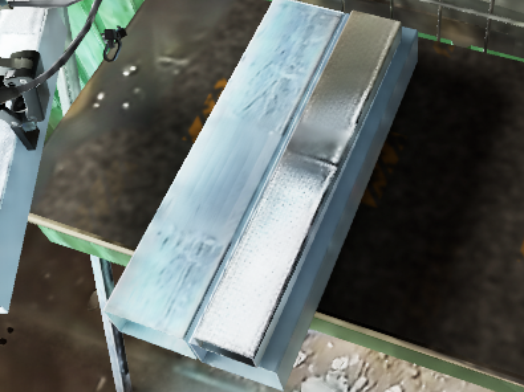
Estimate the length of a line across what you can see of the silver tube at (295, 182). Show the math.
Physical size ≈ 5.4 cm
Endpoints: (273, 172), (331, 198)
Size in the image = √((331 − 273)² + (198 − 172)²) = 64 px
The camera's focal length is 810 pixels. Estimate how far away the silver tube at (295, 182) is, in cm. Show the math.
Depth = focal length × physical size ÷ size in the image = 810 × 5.4 ÷ 64 = 68.3 cm
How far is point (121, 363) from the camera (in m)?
1.32
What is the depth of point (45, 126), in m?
0.73
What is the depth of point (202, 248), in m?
0.68
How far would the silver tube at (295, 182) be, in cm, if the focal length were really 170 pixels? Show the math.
Depth = focal length × physical size ÷ size in the image = 170 × 5.4 ÷ 64 = 14.3 cm
